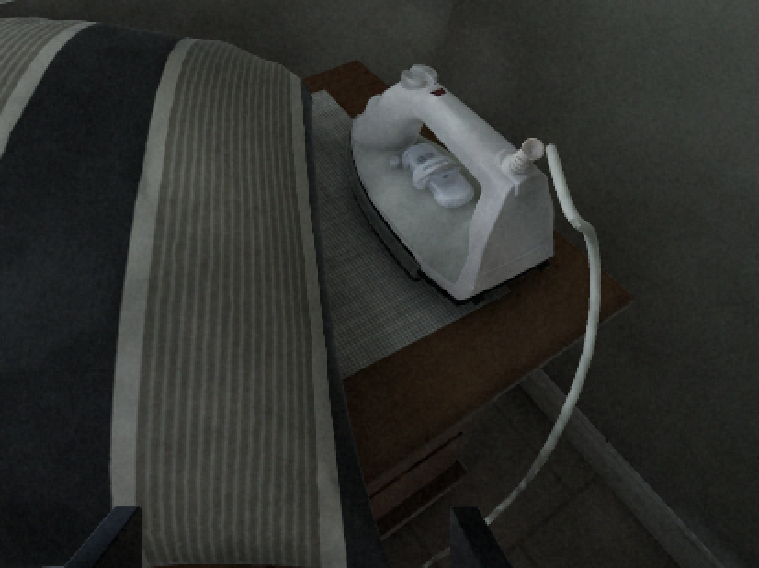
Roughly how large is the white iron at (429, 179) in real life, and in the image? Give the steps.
Real span ≈ 22.6 cm
Opposite edges: (351, 126), (549, 260)
Span in the image = √((549 - 351)² + (260 - 126)²) = 239 px
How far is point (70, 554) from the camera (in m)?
0.246
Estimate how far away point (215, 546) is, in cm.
25.2
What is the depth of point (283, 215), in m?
0.332
